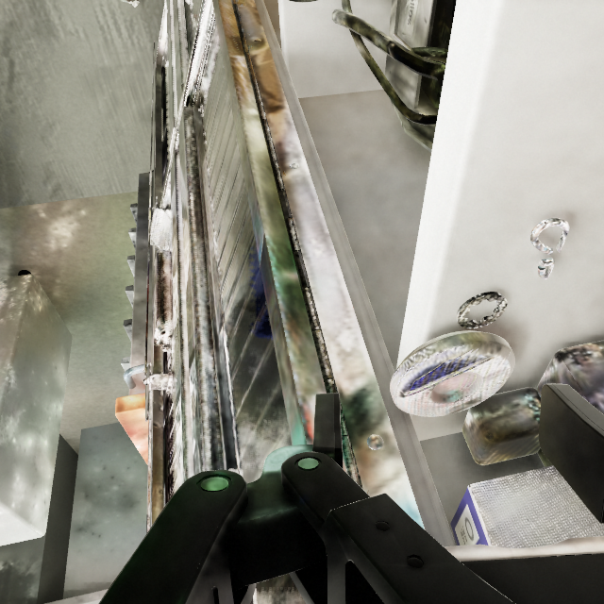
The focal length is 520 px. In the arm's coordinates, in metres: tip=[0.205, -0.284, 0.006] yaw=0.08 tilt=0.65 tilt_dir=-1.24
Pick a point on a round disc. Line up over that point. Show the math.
Round disc: pixel (458, 384)
Spot straight below the gripper: (423, 379)
Error right in the picture ≈ 0.016 m
Error up in the picture ≈ -0.014 m
Picture right, in the arm's axes = (cos(yaw), sin(yaw)) = (cos(0.08), sin(0.08)) = (0.997, 0.080)
Picture up, in the arm's axes = (-sin(yaw), cos(yaw)) = (-0.080, 0.997)
Move = error right * picture right + error up * picture up = 0.016 * (0.997, 0.080) + (-0.014) * (-0.080, 0.997) = (0.017, -0.013) m
Target = tip + move = (0.205, -0.284) + (0.017, -0.013) = (0.222, -0.297) m
Length of the move = sqrt(0.017^2 + (-0.013)^2) = 0.021 m
Lined up to begin with (within 0.02 m)? 0.021 >= 0.02, so no
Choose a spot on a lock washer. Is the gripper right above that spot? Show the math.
Lock washer: pixel (462, 317)
Spot straight below the gripper: (423, 379)
Error right in the picture ≈ 0.014 m
Error up in the picture ≈ 0.017 m
Picture right, in the arm's axes = (cos(yaw), sin(yaw)) = (cos(0.08), sin(0.08)) = (0.997, 0.080)
Picture up, in the arm's axes = (-sin(yaw), cos(yaw)) = (-0.080, 0.997)
Move = error right * picture right + error up * picture up = 0.014 * (0.997, 0.080) + 0.017 * (-0.080, 0.997) = (0.013, 0.018) m
Target = tip + move = (0.205, -0.284) + (0.013, 0.018) = (0.218, -0.266) m
Length of the move = sqrt(0.013^2 + 0.018^2) = 0.022 m
Lined up (within 0.02 m)? 0.022 >= 0.02, so no
